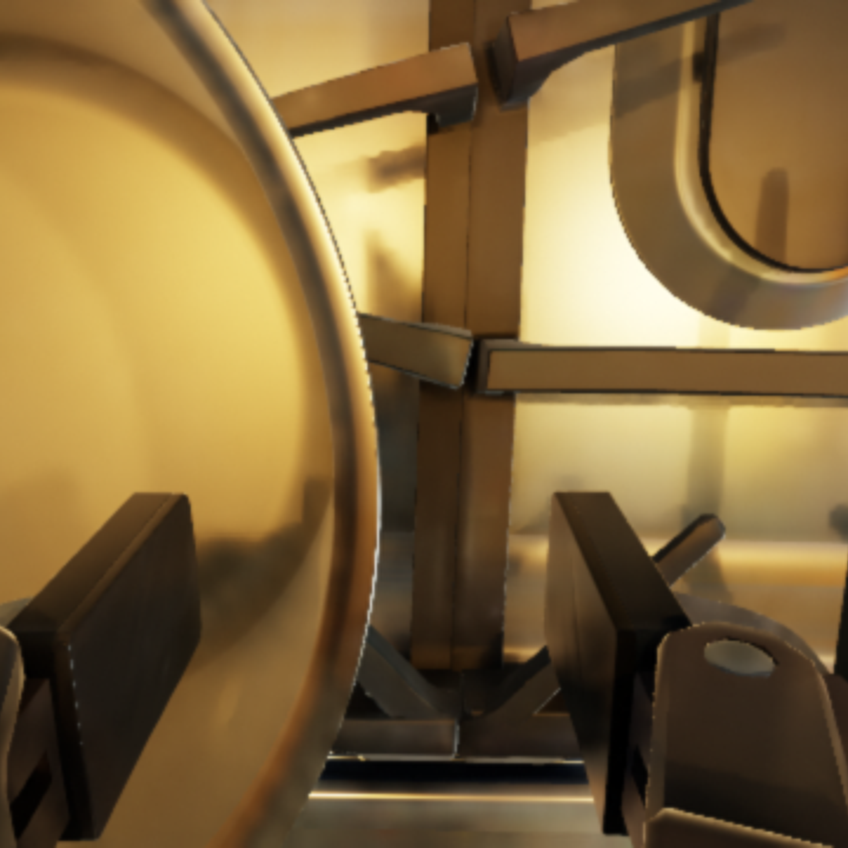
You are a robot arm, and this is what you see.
[request] How big is the sideways gap from the hand to the spot at [625, 22], and which way? Tell me briefly.
[reply] 5.5 cm right, roughly.
[request] how about the spot at [625, 22], up or down from the tool axis in the gripper cam? Tell me briefly.
[reply] Up, in the image.
[request] Give me the depth of the spot at [625, 22]. Tell me briefly.
[reply] Looks like 18.7 cm.
